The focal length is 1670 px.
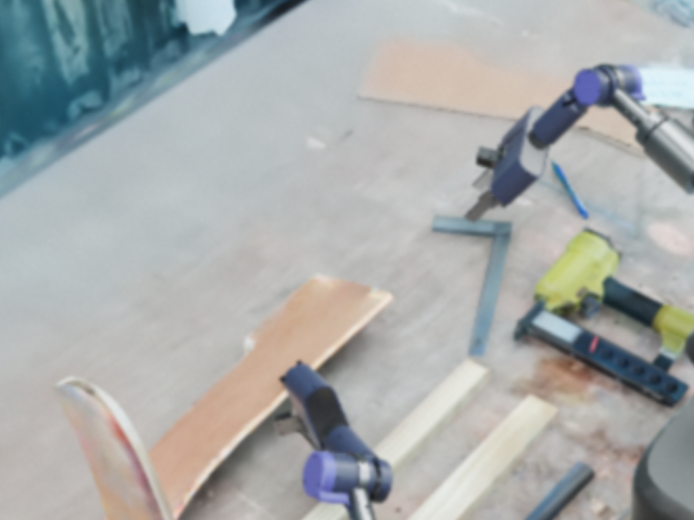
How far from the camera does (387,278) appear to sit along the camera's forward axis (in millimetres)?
2716

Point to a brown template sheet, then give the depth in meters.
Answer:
(465, 88), 3.063 meters

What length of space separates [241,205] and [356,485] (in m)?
0.853

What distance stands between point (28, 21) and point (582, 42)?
3.340ft

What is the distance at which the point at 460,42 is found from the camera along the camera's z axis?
3.177m

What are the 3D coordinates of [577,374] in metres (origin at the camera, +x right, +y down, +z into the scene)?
(0.352, 0.176, 2.531)

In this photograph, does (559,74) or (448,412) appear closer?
(448,412)

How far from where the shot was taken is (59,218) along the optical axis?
288.7 centimetres

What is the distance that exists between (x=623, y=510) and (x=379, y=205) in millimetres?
759

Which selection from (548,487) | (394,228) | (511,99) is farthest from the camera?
(511,99)

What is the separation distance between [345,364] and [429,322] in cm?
15.5

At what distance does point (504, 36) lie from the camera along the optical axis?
3182 millimetres

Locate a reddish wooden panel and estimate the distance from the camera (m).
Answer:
[224, 427], 2.402 m

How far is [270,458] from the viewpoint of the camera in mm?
2459

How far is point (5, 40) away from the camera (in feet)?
9.684

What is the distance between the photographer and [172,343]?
2646 mm

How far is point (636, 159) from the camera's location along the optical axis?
2889 mm

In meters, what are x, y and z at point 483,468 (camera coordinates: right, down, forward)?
(0.196, 0.300, 2.389)

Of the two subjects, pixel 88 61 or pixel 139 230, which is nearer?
pixel 139 230
